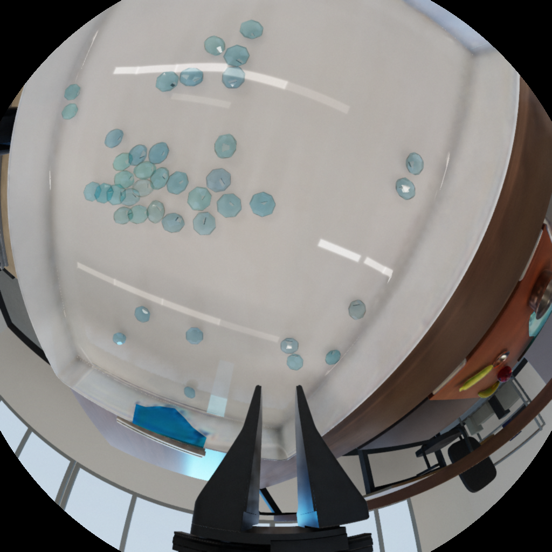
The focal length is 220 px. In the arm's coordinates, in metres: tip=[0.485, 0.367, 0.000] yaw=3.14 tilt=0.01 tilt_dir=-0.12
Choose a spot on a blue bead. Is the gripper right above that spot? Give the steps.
Blue bead: pixel (161, 149)
Going straight down, the gripper lands at: (278, 358)
Gap right in the picture ≈ -0.050 m
Gap up in the picture ≈ 0.125 m
Picture right, in the arm's axes = (cos(yaw), sin(yaw)) = (cos(3.14), sin(3.14)) = (-1.000, 0.002)
Picture up, in the arm's axes = (-sin(yaw), cos(yaw)) = (-0.002, -1.000)
Move = gap right × picture right + gap up × picture up = -0.050 × (-1.000, 0.002) + 0.125 × (-0.002, -1.000) = (0.050, -0.125) m
Goal = tip + move = (0.485, 0.367) + (0.050, -0.125) = (0.535, 0.242) m
Distance to move = √(0.050² + (-0.125)²) = 0.135 m
Lined up (within 0.02 m)? 0.135 ≥ 0.02, so no
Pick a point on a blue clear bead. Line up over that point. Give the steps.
Blue clear bead: pixel (227, 141)
Going straight down, the gripper lands at: (278, 358)
Gap right in the picture ≈ -0.020 m
Gap up in the picture ≈ 0.124 m
Picture right, in the arm's axes = (cos(yaw), sin(yaw)) = (cos(3.14), sin(3.14)) = (-1.000, 0.002)
Picture up, in the arm's axes = (-sin(yaw), cos(yaw)) = (-0.002, -1.000)
Move = gap right × picture right + gap up × picture up = -0.020 × (-1.000, 0.002) + 0.124 × (-0.002, -1.000) = (0.020, -0.124) m
Goal = tip + move = (0.485, 0.367) + (0.020, -0.124) = (0.505, 0.243) m
Distance to move = √(0.020² + (-0.124)²) = 0.126 m
Lined up to begin with (within 0.02 m)? 0.126 ≥ 0.02, so no
